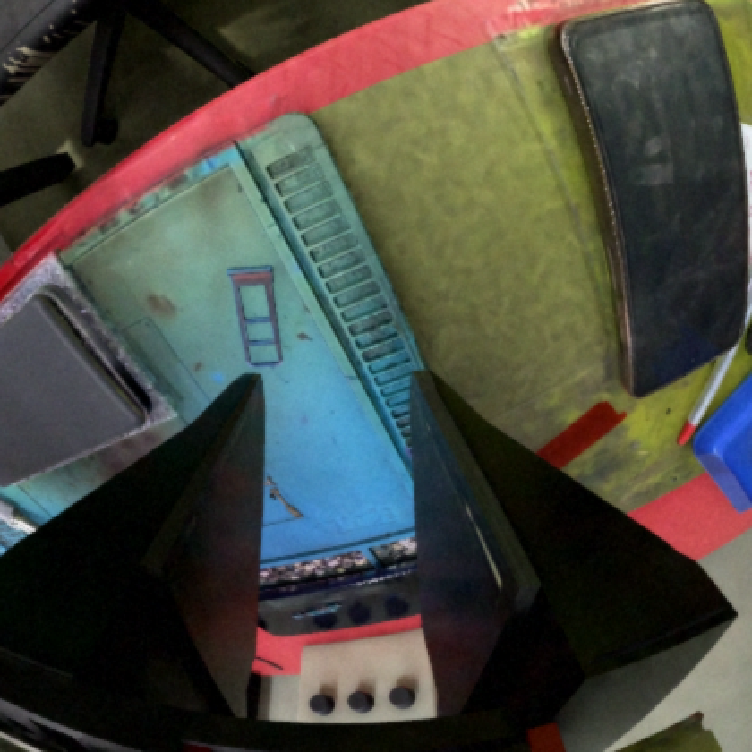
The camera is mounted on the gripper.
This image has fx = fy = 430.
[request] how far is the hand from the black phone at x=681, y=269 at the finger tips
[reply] 148 millimetres away.
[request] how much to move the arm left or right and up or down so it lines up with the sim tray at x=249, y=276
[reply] Adjust 32 millimetres to the left and 27 millimetres up.
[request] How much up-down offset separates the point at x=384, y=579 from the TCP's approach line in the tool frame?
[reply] 156 millimetres down in the wrist view.
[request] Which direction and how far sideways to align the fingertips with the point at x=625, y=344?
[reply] Something like 120 millimetres to the right.
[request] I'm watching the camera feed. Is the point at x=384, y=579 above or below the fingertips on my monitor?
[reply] The point at x=384, y=579 appears below the fingertips in the camera image.
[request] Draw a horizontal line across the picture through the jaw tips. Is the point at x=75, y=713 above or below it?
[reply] The point at x=75, y=713 appears below the jaw tips in the picture.
